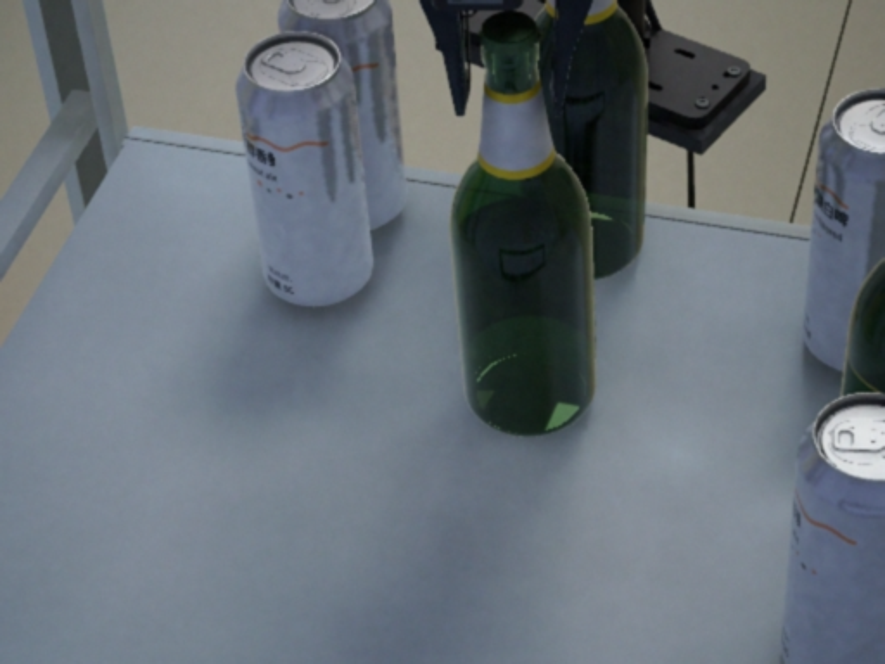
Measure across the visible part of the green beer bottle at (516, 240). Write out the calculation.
Actual size ≈ 7.4 cm
Edge pixels: (451, 245), (592, 236)
Size in pixels = √((592 − 451)² + (245 − 236)²) = 141 px
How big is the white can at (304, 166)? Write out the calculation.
Actual size ≈ 16.6 cm
Edge pixels: (288, 31), (322, 306)
Size in pixels = √((322 − 288)² + (306 − 31)²) = 277 px
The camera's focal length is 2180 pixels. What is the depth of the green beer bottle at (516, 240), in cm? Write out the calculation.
Distance = focal length × actual size / size in pixels = 2180 × 7.4 / 141 = 114.4 cm
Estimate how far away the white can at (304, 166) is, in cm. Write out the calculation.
Distance = focal length × actual size / size in pixels = 2180 × 16.6 / 277 = 130.6 cm
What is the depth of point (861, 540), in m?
0.98
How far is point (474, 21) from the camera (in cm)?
145.8
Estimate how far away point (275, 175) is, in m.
1.23
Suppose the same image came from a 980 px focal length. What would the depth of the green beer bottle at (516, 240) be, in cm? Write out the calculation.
Distance = focal length × actual size / size in pixels = 980 × 7.4 / 141 = 51.4 cm
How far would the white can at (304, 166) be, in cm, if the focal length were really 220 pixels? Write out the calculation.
Distance = focal length × actual size / size in pixels = 220 × 16.6 / 277 = 13.2 cm
